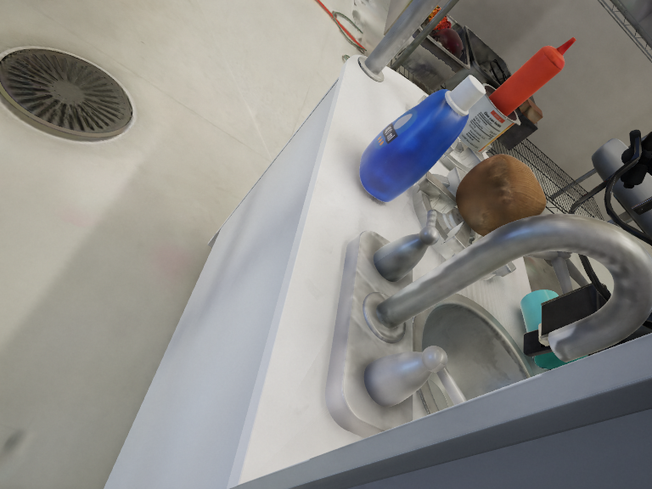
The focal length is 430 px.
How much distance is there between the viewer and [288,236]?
38.0cm

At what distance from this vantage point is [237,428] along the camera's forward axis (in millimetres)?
257

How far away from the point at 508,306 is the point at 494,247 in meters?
0.250

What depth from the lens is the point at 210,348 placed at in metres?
0.406

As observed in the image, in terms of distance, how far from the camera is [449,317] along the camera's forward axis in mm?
406

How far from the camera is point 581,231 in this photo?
0.214 meters

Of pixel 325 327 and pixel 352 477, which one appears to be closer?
pixel 352 477

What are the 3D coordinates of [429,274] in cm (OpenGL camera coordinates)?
(6.4, -1.9, -26.7)

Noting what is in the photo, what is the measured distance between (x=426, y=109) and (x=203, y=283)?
422 millimetres

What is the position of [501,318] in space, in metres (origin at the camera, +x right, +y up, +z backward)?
(0.175, -0.074, -0.433)

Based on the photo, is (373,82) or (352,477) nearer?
(352,477)

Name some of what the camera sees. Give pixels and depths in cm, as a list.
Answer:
- tap spout (636,280): 21.8 cm
- tap knob (409,375): 24.3 cm
- blue detergent bottle (401,147): 36.7 cm

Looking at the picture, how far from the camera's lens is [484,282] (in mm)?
452

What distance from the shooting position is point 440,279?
0.259 metres

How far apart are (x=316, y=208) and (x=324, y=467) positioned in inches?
8.80

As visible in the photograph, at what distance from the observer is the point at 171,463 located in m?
0.330

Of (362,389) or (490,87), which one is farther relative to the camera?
(490,87)

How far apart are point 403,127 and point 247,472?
28.5 centimetres
